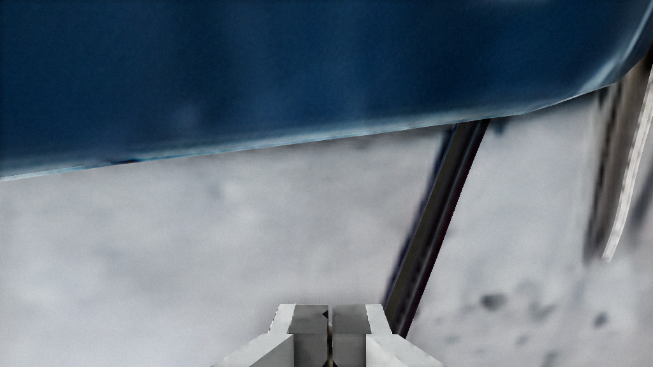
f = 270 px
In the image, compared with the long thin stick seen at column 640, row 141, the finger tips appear lower.
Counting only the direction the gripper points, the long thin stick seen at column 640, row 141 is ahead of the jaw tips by 0.9 centimetres.
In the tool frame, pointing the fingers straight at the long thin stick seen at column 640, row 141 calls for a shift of 9.9 centimetres to the right and 5.7 centimetres up.
